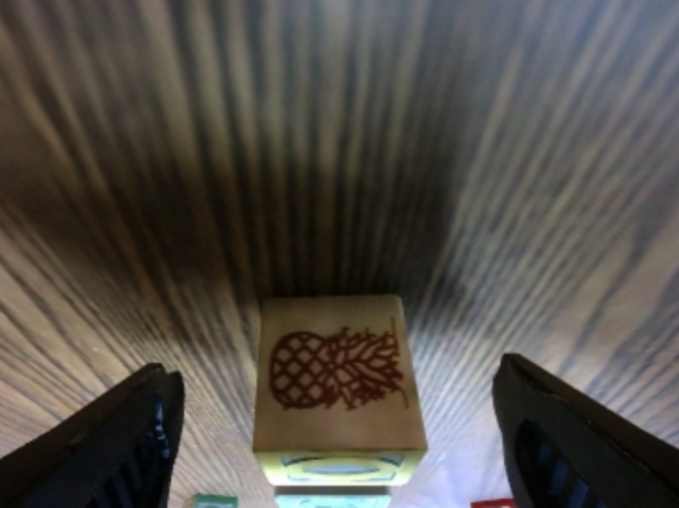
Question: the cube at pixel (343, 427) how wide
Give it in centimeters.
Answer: approximately 2.9 cm

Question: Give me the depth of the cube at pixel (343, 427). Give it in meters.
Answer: approximately 0.071 m

